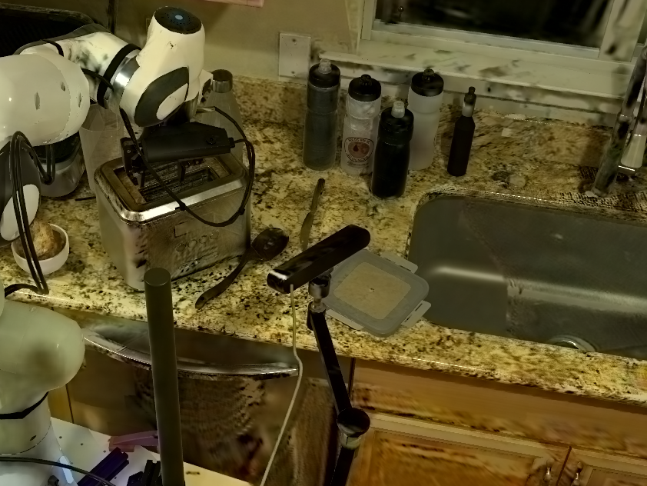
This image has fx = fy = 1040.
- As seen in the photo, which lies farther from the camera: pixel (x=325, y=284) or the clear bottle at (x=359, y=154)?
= clear bottle at (x=359, y=154)
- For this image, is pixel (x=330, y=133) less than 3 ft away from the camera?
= No
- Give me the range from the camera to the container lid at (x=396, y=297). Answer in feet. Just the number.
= 6.5
